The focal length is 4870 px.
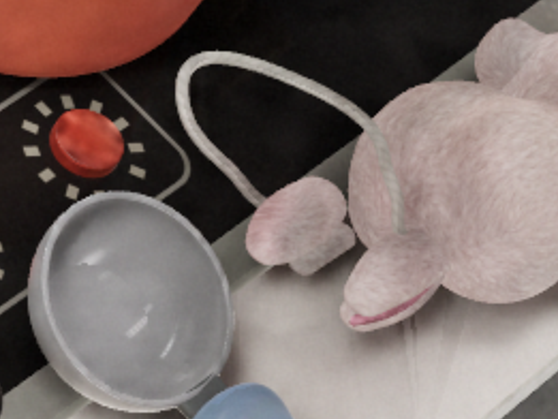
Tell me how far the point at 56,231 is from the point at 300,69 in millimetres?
85

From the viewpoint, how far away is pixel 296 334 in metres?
0.795

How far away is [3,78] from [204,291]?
54 millimetres

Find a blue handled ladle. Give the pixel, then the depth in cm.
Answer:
(122, 338), 77.2 cm

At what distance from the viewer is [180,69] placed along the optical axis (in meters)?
0.794

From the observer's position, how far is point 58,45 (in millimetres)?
787

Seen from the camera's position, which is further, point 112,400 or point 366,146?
point 366,146

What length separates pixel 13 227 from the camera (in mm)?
779

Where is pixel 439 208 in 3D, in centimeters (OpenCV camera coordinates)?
(2.6, 0.0, 79.5)

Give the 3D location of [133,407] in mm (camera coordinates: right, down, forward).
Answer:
(-22, 31, 752)

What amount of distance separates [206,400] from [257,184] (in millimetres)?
58

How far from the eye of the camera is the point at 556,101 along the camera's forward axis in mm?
810

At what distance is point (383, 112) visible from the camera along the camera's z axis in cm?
80.9

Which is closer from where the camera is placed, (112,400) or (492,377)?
(112,400)

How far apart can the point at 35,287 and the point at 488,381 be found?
9.3 centimetres

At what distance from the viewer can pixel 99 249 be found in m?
0.771

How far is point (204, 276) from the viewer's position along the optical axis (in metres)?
0.771
